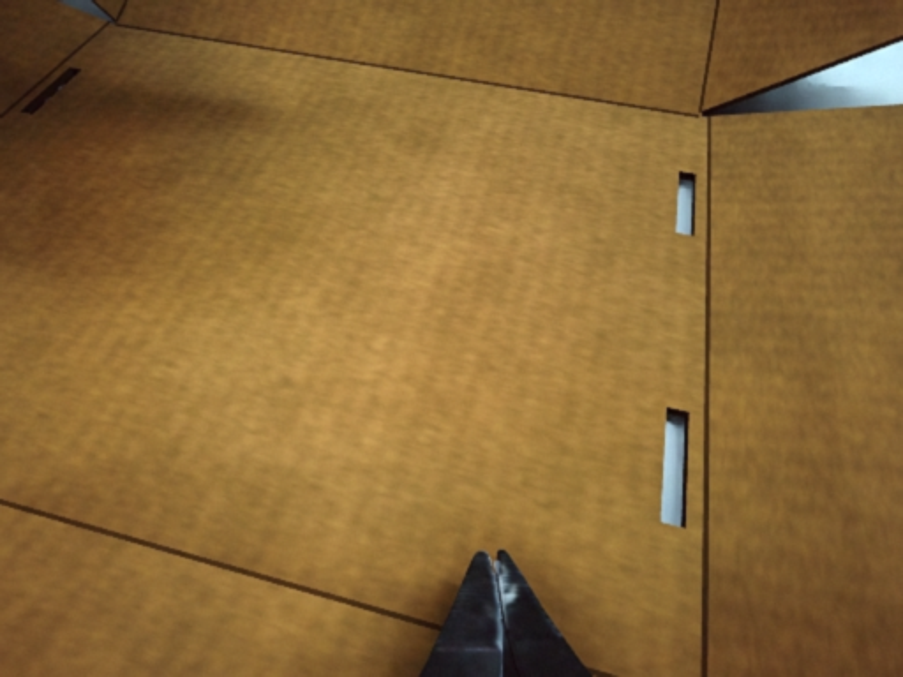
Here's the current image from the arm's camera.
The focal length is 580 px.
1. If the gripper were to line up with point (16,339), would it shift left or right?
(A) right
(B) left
(B) left
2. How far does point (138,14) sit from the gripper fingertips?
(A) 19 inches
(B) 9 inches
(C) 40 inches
(B) 9 inches
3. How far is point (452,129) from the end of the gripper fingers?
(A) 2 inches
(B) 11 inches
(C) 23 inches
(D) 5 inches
(D) 5 inches
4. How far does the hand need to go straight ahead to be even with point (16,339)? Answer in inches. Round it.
2 inches.
